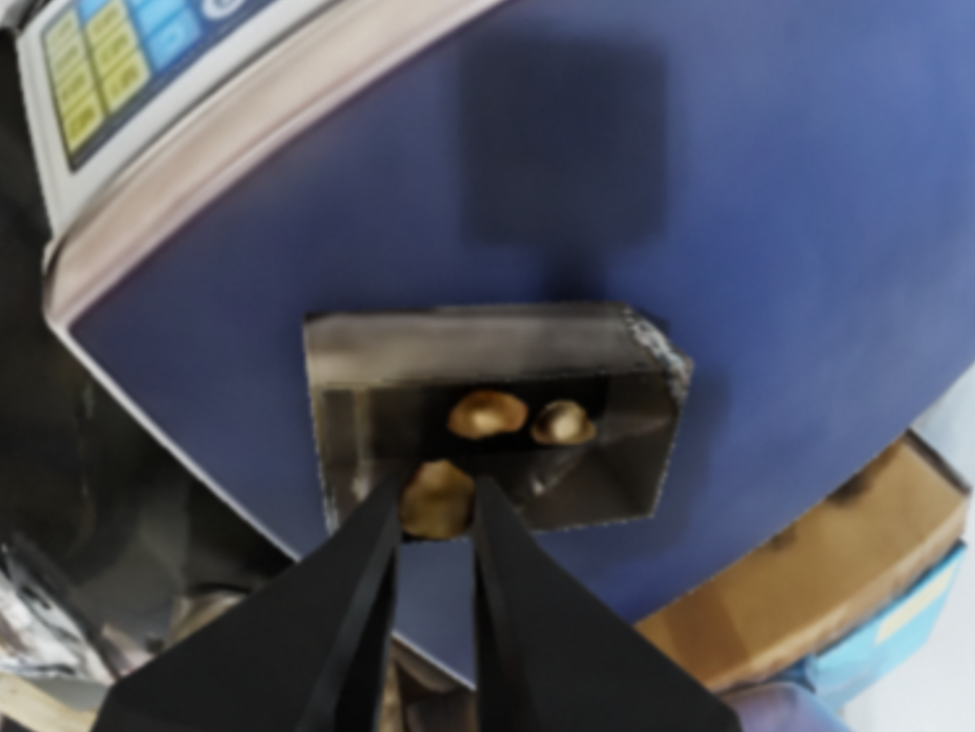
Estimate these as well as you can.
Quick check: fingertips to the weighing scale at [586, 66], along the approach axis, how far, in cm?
3.8

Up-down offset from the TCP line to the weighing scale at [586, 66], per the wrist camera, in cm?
up 8.2

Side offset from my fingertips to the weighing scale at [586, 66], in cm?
right 2.9

